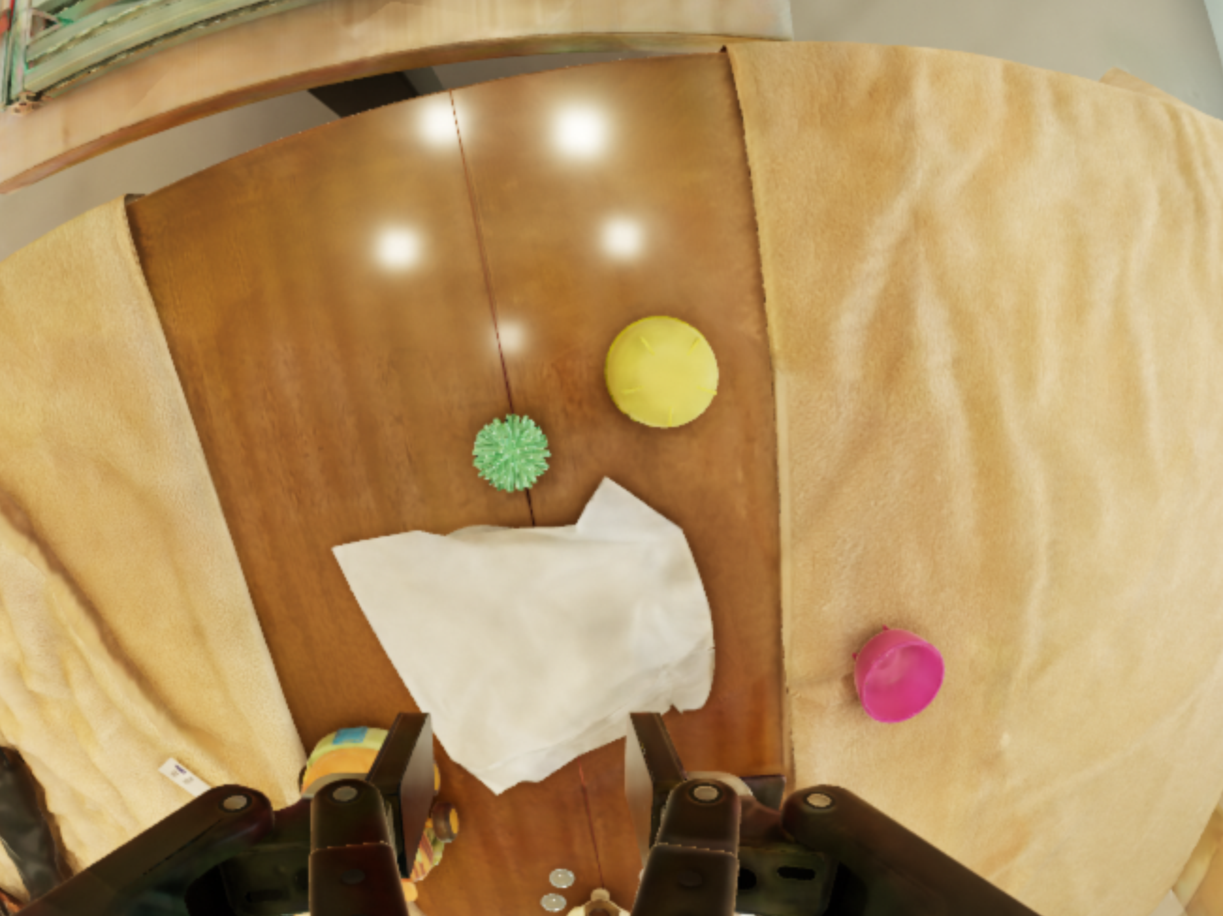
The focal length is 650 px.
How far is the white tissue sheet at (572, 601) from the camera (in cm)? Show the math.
Actual span ≈ 19.4 cm
Edges: (402, 679), (689, 549)
Span in the image = sqrt((689 - 402)^2 + (679 - 549)^2) = 315 px
Depth = focal length * actual span / span in the image = 650 * 19.4 / 315 = 40.0 cm
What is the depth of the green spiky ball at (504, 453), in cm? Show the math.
Actual span ≈ 3.5 cm
Edges: (474, 459), (543, 447)
Span in the image = sqrt((543 - 474)^2 + (459 - 447)^2) = 70 px
Depth = focal length * actual span / span in the image = 650 * 3.5 / 70 = 32.5 cm
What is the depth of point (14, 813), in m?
0.421
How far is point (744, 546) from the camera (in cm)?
36.4
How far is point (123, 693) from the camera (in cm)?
37.4
